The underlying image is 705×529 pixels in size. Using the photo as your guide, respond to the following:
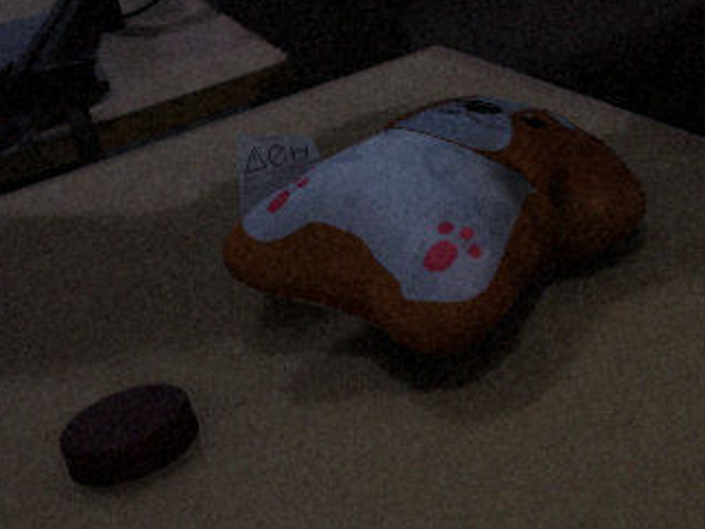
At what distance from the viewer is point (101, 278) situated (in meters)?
0.57

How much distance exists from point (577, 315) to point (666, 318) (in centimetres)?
3.1

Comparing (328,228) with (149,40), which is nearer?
(328,228)

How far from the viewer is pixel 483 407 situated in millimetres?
376

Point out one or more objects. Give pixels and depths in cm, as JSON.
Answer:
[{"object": "dark maroon bottle cap", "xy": [125, 433], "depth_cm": 39.9}]

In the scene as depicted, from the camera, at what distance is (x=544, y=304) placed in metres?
0.42

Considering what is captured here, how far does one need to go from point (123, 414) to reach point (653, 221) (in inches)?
7.65

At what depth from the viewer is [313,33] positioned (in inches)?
81.88

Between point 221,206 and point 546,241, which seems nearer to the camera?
point 546,241

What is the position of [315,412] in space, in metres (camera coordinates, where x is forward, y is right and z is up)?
(0.403, -0.011, -0.045)

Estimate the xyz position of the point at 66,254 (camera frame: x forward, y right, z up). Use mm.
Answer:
(609, -129, 5)

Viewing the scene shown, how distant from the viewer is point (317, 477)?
0.37 metres

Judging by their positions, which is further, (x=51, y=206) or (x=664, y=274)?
(x=51, y=206)

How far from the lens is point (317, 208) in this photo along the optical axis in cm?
41.3

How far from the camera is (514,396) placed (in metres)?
0.38

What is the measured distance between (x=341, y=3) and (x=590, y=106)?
4.387ft

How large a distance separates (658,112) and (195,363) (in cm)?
178.0

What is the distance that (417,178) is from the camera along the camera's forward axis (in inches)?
15.89
